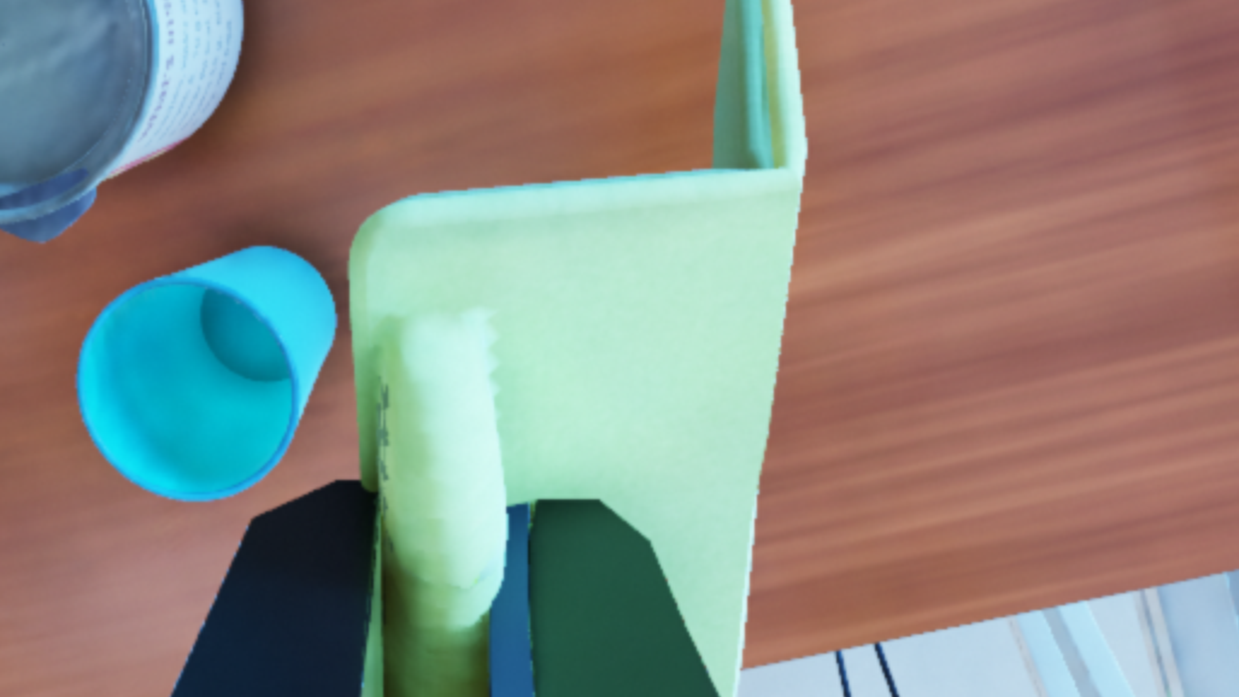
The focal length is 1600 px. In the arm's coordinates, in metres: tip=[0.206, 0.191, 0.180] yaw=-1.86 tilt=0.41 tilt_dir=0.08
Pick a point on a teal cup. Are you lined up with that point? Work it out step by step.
Teal cup: pixel (213, 389)
Where the gripper would land: (589, 199)
Error right in the image: about -0.075 m
Error up in the image: about -0.039 m
Image right, in the arm's axes = (cos(yaw), sin(yaw)) = (cos(-1.86), sin(-1.86)) = (-0.285, -0.958)
Image up, in the arm's axes = (-sin(yaw), cos(yaw)) = (0.958, -0.285)
Move = error right * image right + error up * image up = -0.075 * (-0.285, -0.958) + (-0.039) * (0.958, -0.285) = (-0.016, 0.083) m
Goal = tip + move = (0.206, 0.191) + (-0.016, 0.083) = (0.190, 0.274) m
Length of the move = sqrt((-0.016)^2 + 0.083^2) = 0.085 m
Lined up (within 0.02 m)? 0.085 >= 0.02, so no
